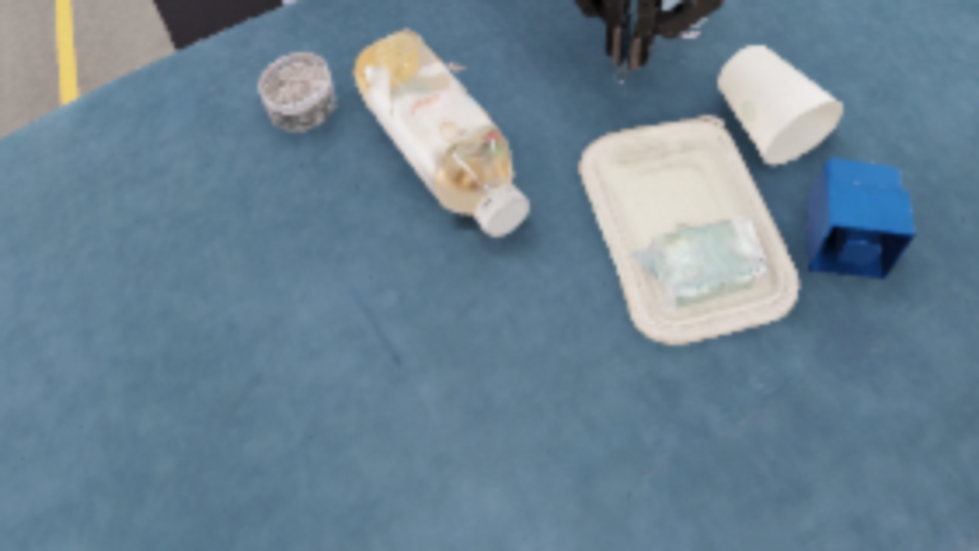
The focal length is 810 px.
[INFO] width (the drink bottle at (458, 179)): 6 cm
